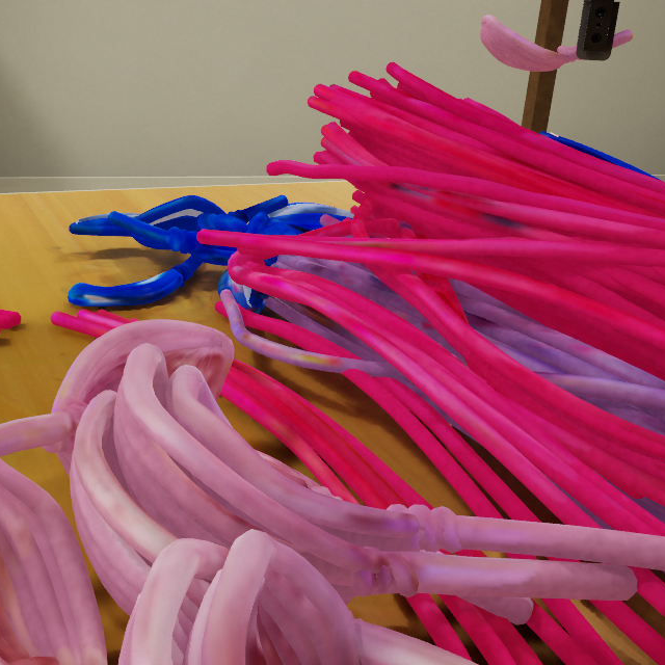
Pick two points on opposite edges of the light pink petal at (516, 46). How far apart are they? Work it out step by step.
Physical size ≈ 6.1 cm
Opposite edges: (480, 33), (564, 64)
Size in pixels = √((564 - 480)² + (64 - 33)²) = 90 px
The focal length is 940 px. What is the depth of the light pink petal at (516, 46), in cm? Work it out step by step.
Distance from the camera = focal length × physical size / size in pixels = 940 × 6.1 / 90 = 63.7 cm
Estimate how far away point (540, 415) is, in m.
0.265
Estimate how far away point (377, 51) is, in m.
2.532
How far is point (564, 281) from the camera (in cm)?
30.5
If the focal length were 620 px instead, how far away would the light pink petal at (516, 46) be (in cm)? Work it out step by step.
Distance from the camera = focal length × physical size / size in pixels = 620 × 6.1 / 90 = 42.0 cm
